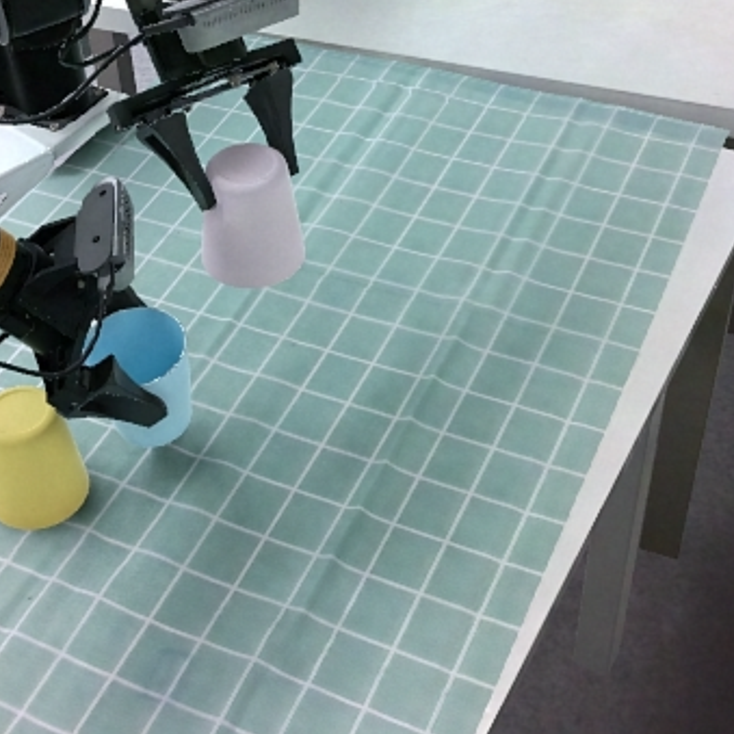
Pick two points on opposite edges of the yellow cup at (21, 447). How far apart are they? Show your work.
Actual size ≈ 10.2 cm
Endpoints: (0, 394), (52, 525)
Size in pixels = √((52 − 0)² + (525 − 394)²) = 141 px
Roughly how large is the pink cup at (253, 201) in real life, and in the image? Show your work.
Actual size ≈ 10.1 cm
Endpoints: (253, 143), (253, 287)
Size in pixels = 287 − 143 = 144 px
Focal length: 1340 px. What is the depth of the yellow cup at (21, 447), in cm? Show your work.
Depth = focal length × actual size / size in pixels = 1340 × 10.2 / 141 = 96.9 cm
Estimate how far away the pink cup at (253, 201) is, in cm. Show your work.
Depth = focal length × actual size / size in pixels = 1340 × 10.1 / 144 = 94.0 cm
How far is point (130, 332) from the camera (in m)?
0.971
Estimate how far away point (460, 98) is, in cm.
132.4
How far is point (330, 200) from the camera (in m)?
1.221
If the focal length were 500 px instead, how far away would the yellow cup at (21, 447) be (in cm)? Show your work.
Depth = focal length × actual size / size in pixels = 500 × 10.2 / 141 = 36.2 cm
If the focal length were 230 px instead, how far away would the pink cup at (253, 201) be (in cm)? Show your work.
Depth = focal length × actual size / size in pixels = 230 × 10.1 / 144 = 16.1 cm
